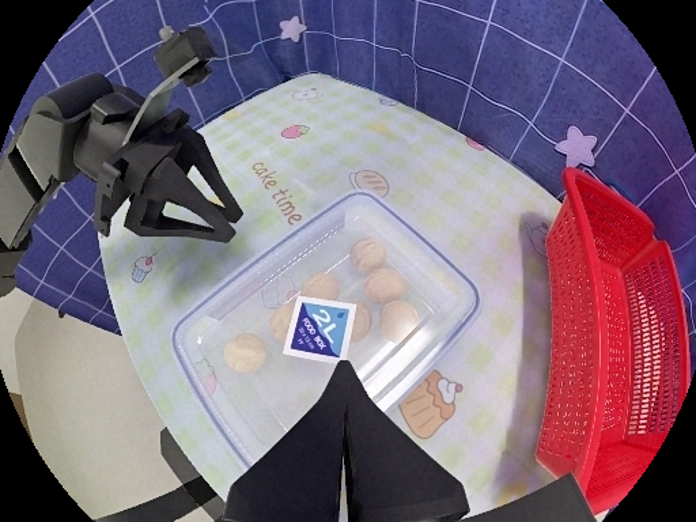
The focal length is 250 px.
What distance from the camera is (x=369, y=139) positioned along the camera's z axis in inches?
14.12

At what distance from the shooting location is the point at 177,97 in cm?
33.0

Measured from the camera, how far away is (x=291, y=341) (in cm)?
14.6

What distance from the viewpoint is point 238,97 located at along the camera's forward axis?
44.2 cm

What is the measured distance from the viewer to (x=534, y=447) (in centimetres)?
16.0

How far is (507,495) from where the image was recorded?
0.453 feet

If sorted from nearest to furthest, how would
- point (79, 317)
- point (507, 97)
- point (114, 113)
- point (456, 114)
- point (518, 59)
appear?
point (114, 113) < point (518, 59) < point (507, 97) < point (456, 114) < point (79, 317)

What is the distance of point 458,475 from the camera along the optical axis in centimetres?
15.9

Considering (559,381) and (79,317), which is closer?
(559,381)

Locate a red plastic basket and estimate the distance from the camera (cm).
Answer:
(596,348), 11.1 cm

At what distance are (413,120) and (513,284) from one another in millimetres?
320

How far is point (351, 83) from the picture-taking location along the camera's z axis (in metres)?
0.462

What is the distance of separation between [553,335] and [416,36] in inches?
17.25

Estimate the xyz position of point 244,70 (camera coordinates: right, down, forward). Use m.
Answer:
(-0.225, -0.412, 0.399)

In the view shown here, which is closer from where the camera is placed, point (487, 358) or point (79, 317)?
point (487, 358)

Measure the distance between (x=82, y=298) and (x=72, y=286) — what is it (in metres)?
0.050

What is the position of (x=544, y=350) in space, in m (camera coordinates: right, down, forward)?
(0.220, 0.100, 0.209)

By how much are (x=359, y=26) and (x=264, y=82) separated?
0.858 ft
